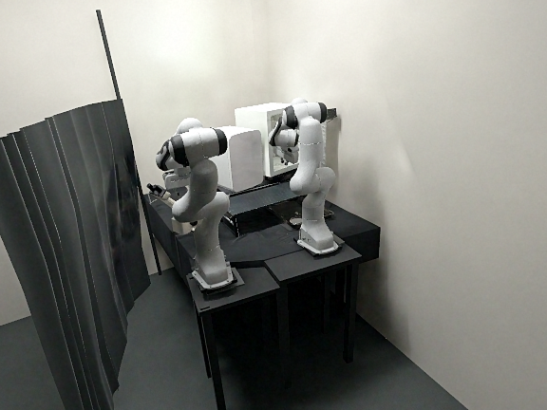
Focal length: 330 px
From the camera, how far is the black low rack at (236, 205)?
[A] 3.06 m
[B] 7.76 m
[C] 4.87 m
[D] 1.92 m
D
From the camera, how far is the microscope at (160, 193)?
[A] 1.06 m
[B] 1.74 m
B
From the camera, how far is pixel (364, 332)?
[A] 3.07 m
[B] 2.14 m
B
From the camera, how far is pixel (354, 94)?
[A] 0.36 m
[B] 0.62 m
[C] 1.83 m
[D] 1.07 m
C
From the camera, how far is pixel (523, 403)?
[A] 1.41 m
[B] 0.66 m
A
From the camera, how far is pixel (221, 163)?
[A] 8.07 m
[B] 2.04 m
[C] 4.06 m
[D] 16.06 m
B
